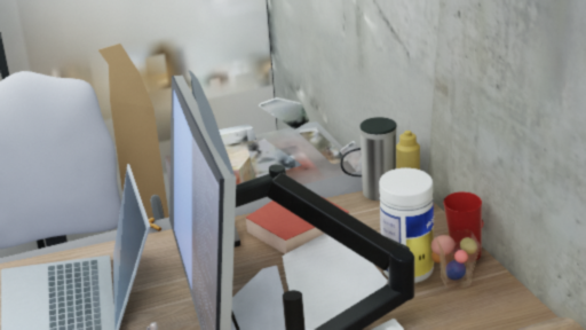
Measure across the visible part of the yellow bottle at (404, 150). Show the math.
Physical span ≈ 5.5 cm
Opposite edges: (396, 150), (420, 150)
Span in pixels = 420 - 396 = 24 px
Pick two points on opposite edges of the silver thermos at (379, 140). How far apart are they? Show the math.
Physical span ≈ 15.9 cm
Opposite edges: (361, 176), (391, 119)
Span in pixels = √((391 - 361)² + (176 - 119)²) = 64 px
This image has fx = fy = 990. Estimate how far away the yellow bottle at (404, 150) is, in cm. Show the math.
Distance from the camera = focal length × physical span / span in pixels = 990 × 5.5 / 24 = 226.9 cm
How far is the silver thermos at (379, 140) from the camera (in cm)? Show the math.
Distance from the camera = focal length × physical span / span in pixels = 990 × 15.9 / 64 = 246.0 cm
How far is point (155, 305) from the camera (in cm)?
206.2
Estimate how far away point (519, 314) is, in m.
1.953
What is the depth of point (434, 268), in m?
2.114
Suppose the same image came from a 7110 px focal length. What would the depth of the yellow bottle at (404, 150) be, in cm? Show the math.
Distance from the camera = focal length × physical span / span in pixels = 7110 × 5.5 / 24 = 1629.4 cm
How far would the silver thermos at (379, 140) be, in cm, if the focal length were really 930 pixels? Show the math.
Distance from the camera = focal length × physical span / span in pixels = 930 × 15.9 / 64 = 231.0 cm
